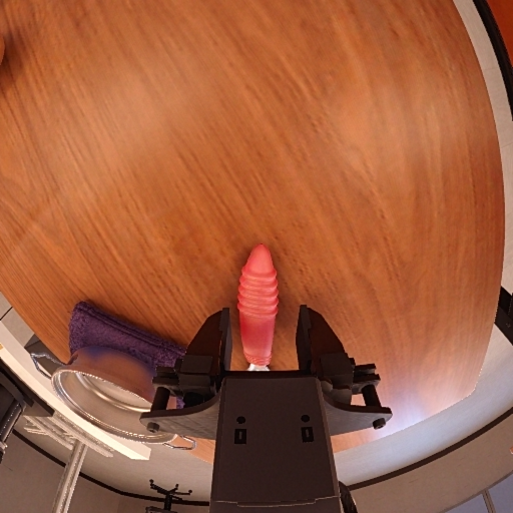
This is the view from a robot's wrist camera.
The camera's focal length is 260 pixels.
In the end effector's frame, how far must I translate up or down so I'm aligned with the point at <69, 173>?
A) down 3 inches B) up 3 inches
B
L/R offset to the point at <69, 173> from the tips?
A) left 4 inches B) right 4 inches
A
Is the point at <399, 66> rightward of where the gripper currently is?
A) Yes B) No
A
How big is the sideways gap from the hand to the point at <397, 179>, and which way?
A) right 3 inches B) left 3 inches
A
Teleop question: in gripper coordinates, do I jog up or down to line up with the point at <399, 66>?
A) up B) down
A
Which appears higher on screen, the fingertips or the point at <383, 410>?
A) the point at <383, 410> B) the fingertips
B
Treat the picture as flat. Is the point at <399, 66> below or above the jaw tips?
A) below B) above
B
